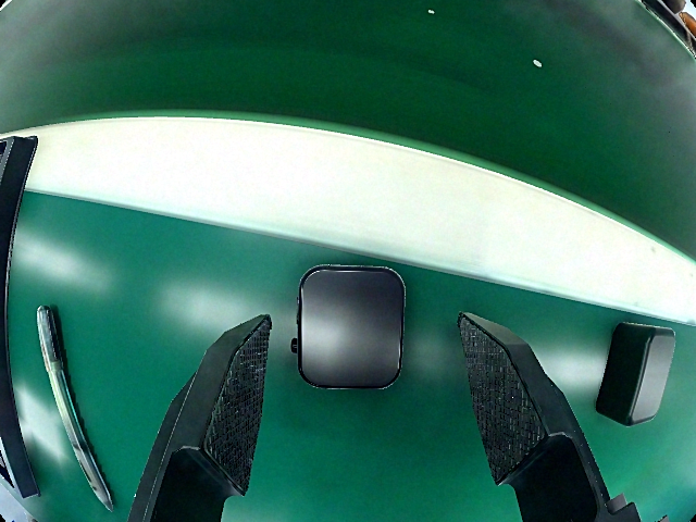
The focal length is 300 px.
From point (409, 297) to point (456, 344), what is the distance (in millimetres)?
29

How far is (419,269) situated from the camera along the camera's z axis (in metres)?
0.118

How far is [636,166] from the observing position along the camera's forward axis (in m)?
0.128

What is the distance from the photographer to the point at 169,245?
117mm

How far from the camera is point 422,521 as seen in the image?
110mm

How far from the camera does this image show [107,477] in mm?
106

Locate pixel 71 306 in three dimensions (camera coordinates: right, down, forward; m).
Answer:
(-0.155, 0.025, 0.113)

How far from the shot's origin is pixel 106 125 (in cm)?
12.0

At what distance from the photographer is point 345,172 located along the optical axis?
12.0 cm

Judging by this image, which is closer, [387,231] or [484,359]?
[484,359]

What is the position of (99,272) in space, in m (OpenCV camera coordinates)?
(-0.128, 0.006, 0.115)

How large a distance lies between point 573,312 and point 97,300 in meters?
0.244

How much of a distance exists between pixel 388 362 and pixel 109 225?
0.486 ft

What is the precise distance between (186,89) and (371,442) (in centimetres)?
19.7

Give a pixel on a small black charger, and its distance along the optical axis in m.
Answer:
[639, 348], 0.093 m

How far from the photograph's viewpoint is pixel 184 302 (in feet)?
0.378
